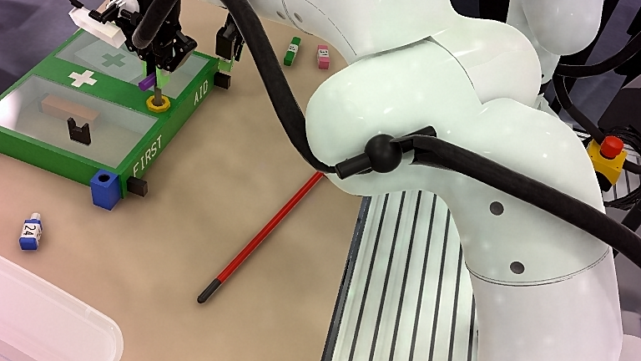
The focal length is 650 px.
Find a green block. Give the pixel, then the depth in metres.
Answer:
[293,46], 1.255 metres

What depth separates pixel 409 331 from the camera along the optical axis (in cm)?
103.1

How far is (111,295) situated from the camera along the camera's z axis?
2.748ft

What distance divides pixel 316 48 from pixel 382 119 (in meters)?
0.861

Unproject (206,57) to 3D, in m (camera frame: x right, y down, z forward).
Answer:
(-0.200, -0.216, 1.136)

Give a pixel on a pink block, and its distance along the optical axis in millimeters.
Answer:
[323,59], 1234 millimeters

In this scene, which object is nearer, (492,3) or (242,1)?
(242,1)

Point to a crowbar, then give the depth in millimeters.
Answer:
[275, 220], 951 millimeters

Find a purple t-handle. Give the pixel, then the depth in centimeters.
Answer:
[146,81], 96.5 centimeters

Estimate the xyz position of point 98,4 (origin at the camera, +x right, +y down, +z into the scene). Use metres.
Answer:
(-0.953, -0.753, 2.773)

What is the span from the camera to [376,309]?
1.050 m

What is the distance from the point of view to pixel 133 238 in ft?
2.969

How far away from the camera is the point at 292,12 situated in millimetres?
562

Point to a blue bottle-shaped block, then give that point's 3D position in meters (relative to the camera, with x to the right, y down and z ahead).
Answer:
(26, 243), at (-0.388, 0.083, 0.854)

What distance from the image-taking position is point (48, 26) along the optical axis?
2.620 meters

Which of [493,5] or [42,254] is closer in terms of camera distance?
[42,254]

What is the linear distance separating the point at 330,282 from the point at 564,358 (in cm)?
45.6

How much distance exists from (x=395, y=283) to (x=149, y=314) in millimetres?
433

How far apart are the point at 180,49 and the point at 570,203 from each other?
62.8cm

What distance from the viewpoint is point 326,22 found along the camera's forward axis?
523mm

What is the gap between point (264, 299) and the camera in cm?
86.7

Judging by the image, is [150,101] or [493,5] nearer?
[150,101]
